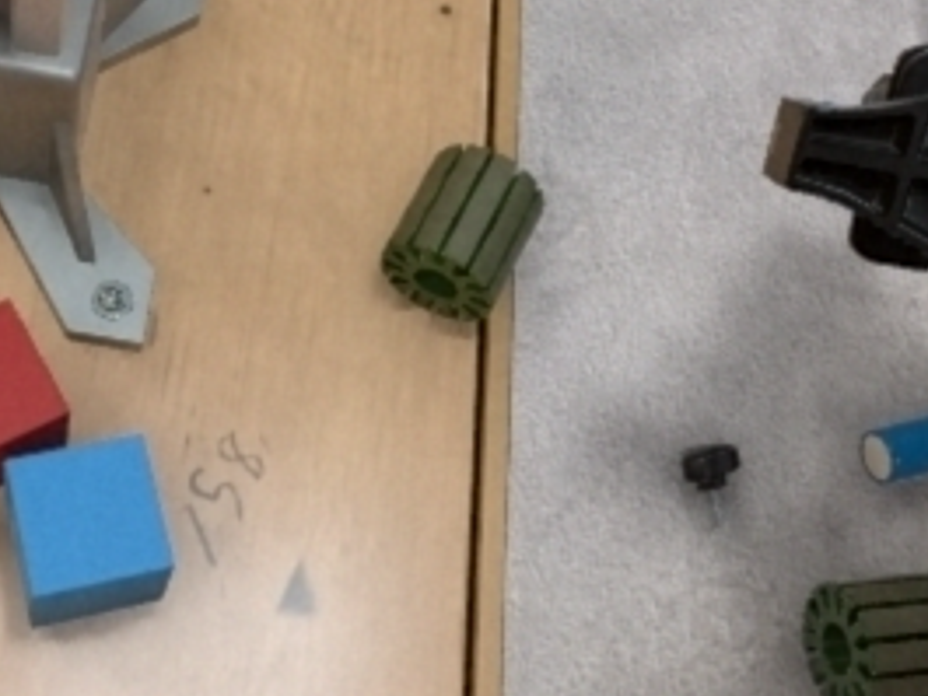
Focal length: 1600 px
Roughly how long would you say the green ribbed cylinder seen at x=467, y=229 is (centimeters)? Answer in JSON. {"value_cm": 5.6}
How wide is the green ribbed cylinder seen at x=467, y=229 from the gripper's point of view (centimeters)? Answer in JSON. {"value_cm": 3.9}
